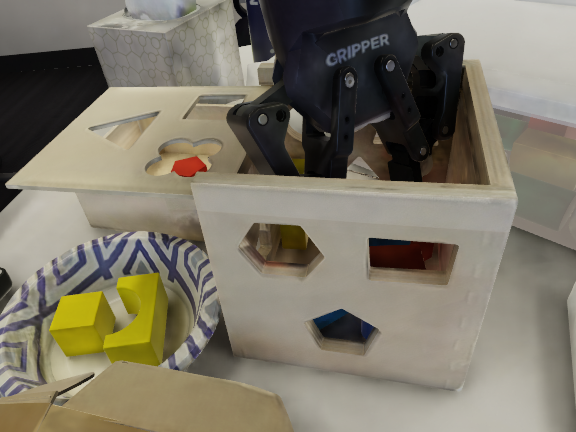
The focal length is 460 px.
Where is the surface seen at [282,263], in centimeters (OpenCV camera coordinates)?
(-0.3, 2.5, 24.9)

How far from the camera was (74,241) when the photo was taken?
41.0 centimetres

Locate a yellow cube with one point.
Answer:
[90,312]

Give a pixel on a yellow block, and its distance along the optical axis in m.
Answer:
(144, 332), 0.284 m

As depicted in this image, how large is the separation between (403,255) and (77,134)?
215mm

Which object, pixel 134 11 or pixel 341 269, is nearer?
pixel 341 269

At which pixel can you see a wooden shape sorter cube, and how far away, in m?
[265,281], 0.248 m

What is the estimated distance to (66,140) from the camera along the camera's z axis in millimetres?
284

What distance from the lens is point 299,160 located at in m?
0.346

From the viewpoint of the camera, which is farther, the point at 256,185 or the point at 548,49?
the point at 548,49

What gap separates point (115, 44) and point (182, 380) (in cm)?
36.9

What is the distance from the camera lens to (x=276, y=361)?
0.297 m

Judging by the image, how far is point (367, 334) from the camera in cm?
29.6

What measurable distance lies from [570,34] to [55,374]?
444 mm

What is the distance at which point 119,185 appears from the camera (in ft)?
0.787

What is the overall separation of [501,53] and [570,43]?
4.9cm

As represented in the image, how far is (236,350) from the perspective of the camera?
11.76 inches

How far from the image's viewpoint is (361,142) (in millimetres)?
332

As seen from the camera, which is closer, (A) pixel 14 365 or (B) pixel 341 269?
(B) pixel 341 269

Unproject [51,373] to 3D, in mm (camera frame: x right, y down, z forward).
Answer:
(-156, 104, 297)
